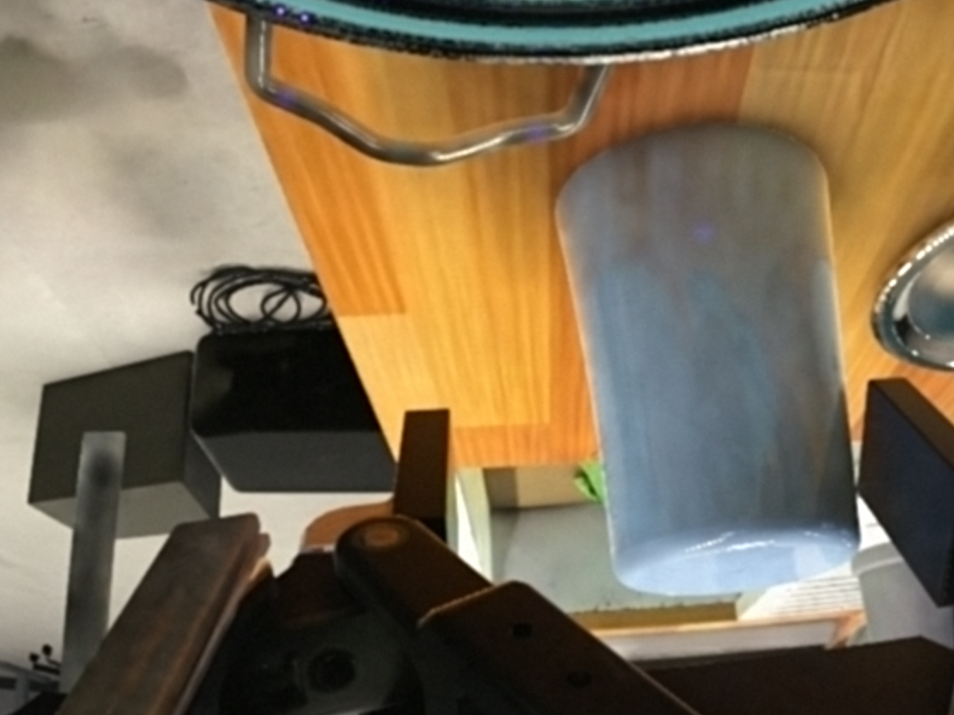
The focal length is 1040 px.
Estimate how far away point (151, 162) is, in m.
1.120
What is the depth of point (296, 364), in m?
1.434
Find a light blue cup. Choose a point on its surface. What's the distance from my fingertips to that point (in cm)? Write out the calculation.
Where the fingertips would meet: at (657, 426), depth ≈ 17.1 cm
Light blue cup: at (695, 279), depth ≈ 15.1 cm
Forward = object depth − fingertip depth = 15.1 − 17.1 = -2.0 cm
Right of the fingertips ≈ 0.2 cm
Down from the fingertips ≈ -2.4 cm
Straight-line distance = √(forward² + right² + down²) = √((-2.0)² + 0.2² + (-2.4)²) = 3.1 cm
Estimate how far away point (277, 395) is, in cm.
141.2
